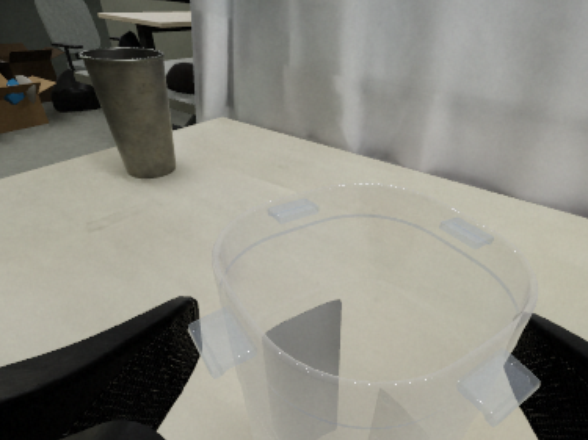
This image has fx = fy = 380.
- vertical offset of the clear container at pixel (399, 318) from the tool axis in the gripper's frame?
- 1.4 centimeters down
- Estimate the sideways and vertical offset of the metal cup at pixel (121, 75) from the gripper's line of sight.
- 25.5 centimeters left; 10.5 centimeters up
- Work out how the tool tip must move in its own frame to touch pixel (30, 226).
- 33.4 centimeters left; 4.5 centimeters down; 26.5 centimeters forward
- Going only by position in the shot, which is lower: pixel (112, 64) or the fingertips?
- the fingertips
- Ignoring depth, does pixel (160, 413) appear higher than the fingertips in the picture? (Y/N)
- N
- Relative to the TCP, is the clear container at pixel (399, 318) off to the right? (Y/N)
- Y
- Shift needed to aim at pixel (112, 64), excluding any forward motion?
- 26.0 centimeters left; 11.5 centimeters up
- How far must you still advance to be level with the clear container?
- 3.1 centimeters
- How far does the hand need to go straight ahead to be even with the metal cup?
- 34.2 centimeters
